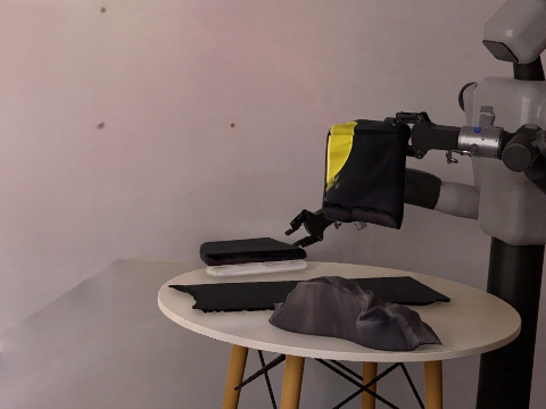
Tell which is farther away: the surface at (350, 177) or the folded black shirt at pixel (211, 256). Use a full sentence.
Answer:
Between the surface at (350, 177) and the folded black shirt at pixel (211, 256), the greater distance from the camera belongs to the folded black shirt at pixel (211, 256).
How far into the scene is the surface at (388, 203), counting from the camera? No need to be exact. Tell me briefly.
Answer:
The depth of the surface at (388, 203) is 239cm.
At what distance from the camera does the surface at (534, 40) appear? No need to be exact. Use a full sentence.
Answer:
Looking through the camera, the surface at (534, 40) is about 284cm away.
